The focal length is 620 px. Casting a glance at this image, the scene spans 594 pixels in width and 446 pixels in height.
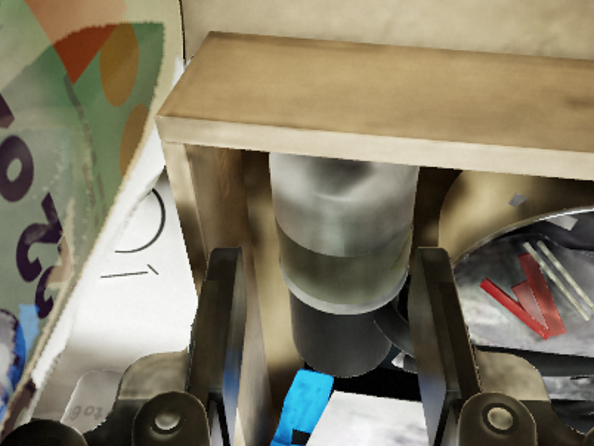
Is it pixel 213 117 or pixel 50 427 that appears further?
pixel 213 117

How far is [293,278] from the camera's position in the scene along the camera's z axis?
171mm

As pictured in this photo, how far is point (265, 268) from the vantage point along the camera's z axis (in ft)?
0.750

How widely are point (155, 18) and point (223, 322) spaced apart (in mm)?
71

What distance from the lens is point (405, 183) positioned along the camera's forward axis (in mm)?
145

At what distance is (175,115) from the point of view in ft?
0.418

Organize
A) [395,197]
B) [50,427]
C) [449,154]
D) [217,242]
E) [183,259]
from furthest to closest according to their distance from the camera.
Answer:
[183,259] > [217,242] > [395,197] > [449,154] > [50,427]

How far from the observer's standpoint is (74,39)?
0.108 metres

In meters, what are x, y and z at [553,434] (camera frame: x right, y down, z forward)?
(0.043, 0.035, 0.103)

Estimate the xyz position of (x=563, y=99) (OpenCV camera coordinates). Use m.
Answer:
(0.057, -0.026, 0.131)

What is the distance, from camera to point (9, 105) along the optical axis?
9.3 centimetres

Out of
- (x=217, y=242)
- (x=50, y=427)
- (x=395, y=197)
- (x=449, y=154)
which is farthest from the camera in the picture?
(x=217, y=242)

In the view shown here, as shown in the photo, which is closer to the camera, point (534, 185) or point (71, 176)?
point (71, 176)

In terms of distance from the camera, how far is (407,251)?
0.166 metres

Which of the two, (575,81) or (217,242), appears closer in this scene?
(575,81)

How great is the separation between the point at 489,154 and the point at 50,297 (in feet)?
0.287

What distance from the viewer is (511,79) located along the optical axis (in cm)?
13.8

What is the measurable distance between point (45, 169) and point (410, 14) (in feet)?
0.295

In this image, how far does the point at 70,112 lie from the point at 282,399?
0.752ft

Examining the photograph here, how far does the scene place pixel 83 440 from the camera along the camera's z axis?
100 millimetres

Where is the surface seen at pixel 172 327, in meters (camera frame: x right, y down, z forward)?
(-0.055, 0.046, 0.276)

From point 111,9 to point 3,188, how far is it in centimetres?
4.5

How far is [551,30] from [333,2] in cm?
5.2
